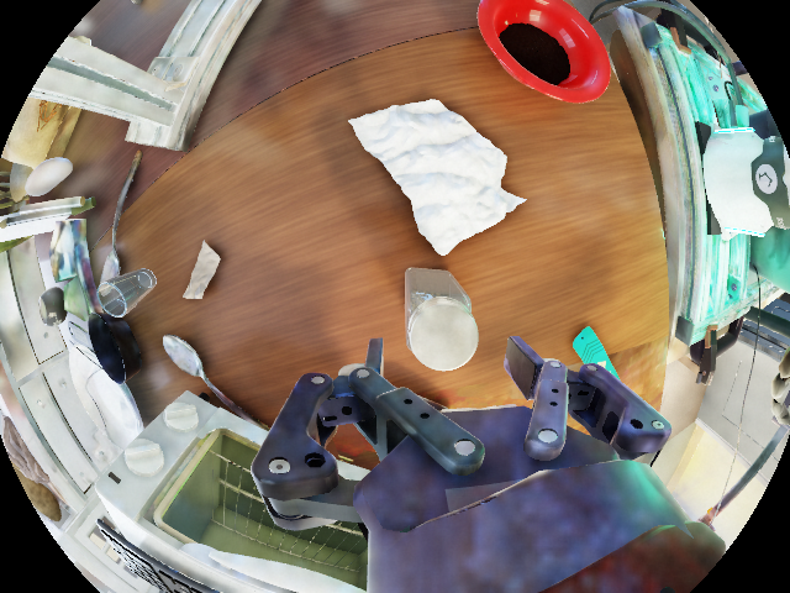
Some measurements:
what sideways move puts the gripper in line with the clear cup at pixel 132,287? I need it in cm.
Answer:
31.6 centimetres left
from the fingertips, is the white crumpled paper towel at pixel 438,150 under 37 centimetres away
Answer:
Yes
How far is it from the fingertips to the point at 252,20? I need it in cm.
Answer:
Approx. 39.7 centimetres
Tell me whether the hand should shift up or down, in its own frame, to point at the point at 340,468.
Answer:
Down
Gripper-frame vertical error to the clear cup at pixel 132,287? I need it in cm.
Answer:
2.5 centimetres up
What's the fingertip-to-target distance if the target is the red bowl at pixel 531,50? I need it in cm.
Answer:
Approx. 30.4 centimetres
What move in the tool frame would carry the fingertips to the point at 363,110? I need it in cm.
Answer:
5.8 centimetres left, 18.0 centimetres up, 11.2 centimetres forward
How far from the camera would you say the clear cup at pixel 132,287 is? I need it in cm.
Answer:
Approx. 22.3 centimetres
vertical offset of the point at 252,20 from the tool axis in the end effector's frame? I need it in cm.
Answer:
32.8 centimetres up
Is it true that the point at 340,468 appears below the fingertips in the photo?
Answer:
Yes
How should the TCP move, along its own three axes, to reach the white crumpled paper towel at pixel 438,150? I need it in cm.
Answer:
0.9 centimetres right, 13.6 centimetres up, 9.3 centimetres forward
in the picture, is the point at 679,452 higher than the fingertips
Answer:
No
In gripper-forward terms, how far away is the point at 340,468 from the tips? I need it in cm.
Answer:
Approx. 7.0 centimetres
